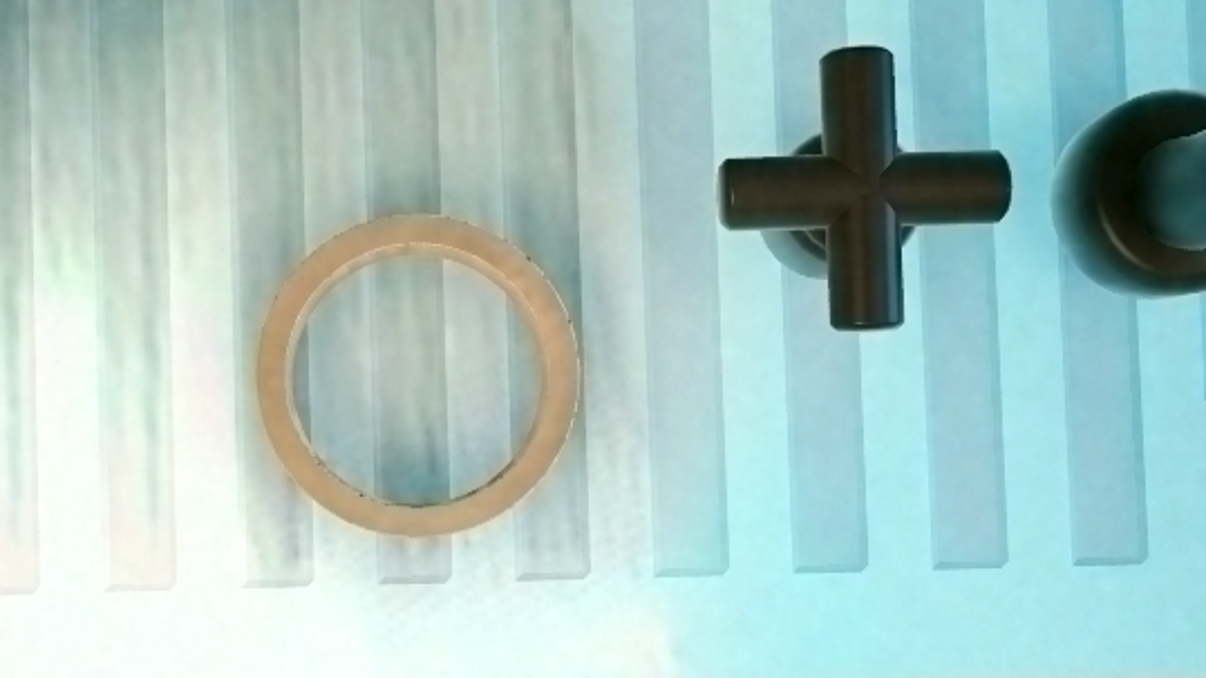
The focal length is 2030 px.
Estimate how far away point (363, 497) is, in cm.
25.3
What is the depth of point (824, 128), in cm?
24.6
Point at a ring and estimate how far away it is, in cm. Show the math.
Position in the image: (520, 473)
Edge pixels: (417, 214), (417, 539)
Span in the image = 539 − 214 = 325 px
Real span ≈ 4.0 cm
Distance from the camera = focal length × real span ÷ span in the image = 2030 × 4.0 ÷ 325 = 25.0 cm
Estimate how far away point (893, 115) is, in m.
0.244
